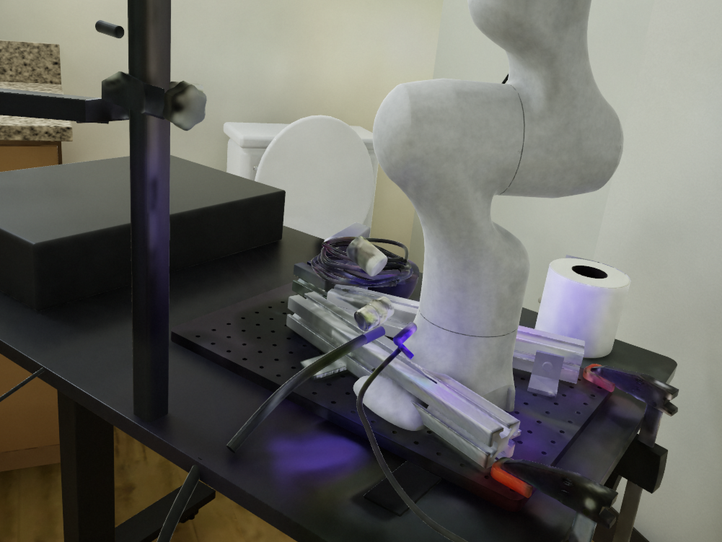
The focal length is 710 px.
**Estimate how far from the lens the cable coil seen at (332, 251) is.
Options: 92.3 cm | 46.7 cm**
92.3 cm

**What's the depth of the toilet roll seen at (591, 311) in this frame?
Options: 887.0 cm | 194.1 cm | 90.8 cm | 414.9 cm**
90.8 cm

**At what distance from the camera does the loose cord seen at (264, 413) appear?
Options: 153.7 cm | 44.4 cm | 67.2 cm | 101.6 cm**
67.2 cm

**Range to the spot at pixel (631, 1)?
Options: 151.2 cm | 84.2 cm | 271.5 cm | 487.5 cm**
151.2 cm

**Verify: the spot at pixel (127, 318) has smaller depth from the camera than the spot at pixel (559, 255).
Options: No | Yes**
Yes

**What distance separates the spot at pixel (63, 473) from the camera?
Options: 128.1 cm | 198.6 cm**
128.1 cm

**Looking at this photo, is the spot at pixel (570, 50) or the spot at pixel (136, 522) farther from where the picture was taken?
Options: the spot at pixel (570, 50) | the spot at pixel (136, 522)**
the spot at pixel (136, 522)

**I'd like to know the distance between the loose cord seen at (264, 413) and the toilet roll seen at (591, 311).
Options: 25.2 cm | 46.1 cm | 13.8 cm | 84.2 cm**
46.1 cm

